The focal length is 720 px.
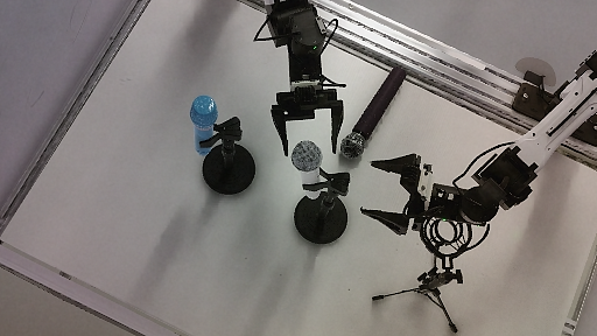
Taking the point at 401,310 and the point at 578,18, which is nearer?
the point at 401,310

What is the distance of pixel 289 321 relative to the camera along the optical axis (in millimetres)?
1435

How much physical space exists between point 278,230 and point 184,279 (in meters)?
0.213

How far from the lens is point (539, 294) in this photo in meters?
1.494

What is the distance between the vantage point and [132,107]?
1.540m

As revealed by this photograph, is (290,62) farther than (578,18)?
No

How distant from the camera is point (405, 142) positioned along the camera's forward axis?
1569mm

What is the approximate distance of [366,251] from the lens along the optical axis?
4.890 feet

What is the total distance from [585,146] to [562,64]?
20.5 cm

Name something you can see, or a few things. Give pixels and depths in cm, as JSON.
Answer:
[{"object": "black tripod microphone stand", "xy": [432, 286], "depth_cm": 137.5}, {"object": "blue microphone", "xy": [203, 114], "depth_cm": 115.1}, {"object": "white microphone", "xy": [306, 162], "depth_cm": 112.0}, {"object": "purple glitter microphone", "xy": [372, 118], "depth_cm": 153.4}]

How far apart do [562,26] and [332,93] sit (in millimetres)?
770

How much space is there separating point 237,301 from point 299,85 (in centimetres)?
50.9

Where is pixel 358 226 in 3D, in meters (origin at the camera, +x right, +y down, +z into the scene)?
(0.125, 0.123, 1.505)

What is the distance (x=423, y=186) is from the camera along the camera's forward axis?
112.5 centimetres

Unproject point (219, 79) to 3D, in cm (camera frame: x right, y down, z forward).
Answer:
(-17.2, -19.3, 157.6)

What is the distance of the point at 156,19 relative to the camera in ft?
5.271

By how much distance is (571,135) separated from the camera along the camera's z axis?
158.8 centimetres

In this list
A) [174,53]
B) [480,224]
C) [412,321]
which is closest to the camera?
[480,224]
